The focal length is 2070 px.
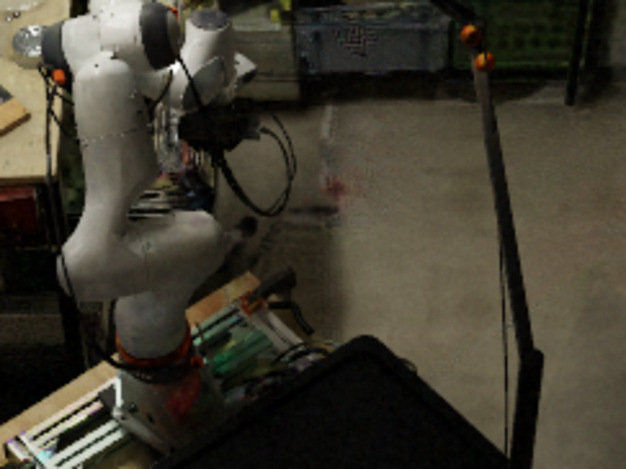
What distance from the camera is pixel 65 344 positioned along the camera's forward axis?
3914 millimetres

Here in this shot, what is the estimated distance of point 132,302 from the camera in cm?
319.6

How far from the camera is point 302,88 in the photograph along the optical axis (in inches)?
197.30

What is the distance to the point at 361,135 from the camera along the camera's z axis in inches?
193.01

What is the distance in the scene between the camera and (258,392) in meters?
3.341

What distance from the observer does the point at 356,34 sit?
4777 mm

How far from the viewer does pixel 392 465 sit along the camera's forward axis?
10.202 feet

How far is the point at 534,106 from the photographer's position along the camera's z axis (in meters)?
4.955
